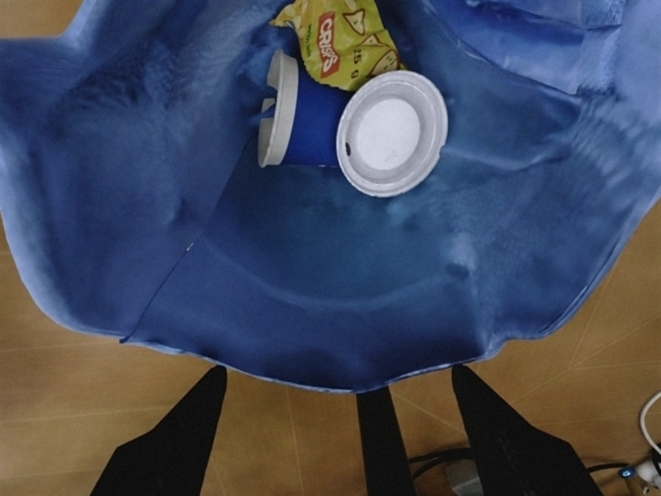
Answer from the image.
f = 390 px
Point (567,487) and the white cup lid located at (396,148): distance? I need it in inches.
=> About 10.2 inches.
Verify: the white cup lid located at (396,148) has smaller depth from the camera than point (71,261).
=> No
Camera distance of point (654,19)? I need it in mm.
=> 121 millimeters from the camera.
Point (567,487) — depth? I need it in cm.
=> Looks like 7.4 centimeters.
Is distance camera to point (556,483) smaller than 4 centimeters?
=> No
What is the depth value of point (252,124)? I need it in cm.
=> It's roughly 34.4 centimeters from the lens.
